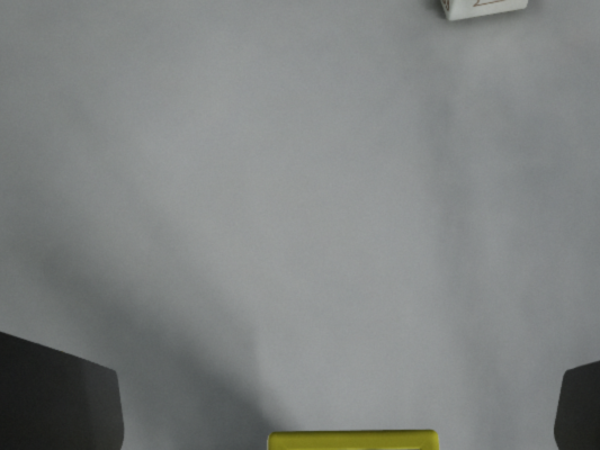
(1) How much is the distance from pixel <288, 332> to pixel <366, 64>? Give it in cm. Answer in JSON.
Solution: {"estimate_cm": 10.2}
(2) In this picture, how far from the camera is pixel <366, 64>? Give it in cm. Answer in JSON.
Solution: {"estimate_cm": 28.6}
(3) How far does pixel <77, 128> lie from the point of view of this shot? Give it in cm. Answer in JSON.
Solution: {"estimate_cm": 27.3}
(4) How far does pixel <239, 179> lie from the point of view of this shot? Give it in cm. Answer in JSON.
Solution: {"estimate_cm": 26.6}
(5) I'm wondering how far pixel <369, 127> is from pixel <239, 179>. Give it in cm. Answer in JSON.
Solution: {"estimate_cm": 4.8}
